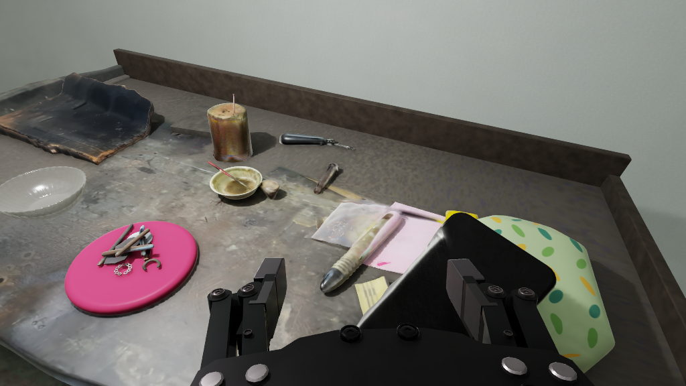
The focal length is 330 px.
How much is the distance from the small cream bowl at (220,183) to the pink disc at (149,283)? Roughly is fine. Approximately 0.17 m.
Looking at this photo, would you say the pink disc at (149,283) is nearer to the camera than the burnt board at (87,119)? Yes.
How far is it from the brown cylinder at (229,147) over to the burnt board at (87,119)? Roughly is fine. Approximately 0.28 m.
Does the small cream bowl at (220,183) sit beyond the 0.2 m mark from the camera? Yes.
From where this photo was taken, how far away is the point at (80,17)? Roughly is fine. Approximately 1.22 m.
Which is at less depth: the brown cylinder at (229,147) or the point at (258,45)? The brown cylinder at (229,147).
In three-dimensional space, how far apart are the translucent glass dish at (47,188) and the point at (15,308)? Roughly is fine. Approximately 0.19 m.
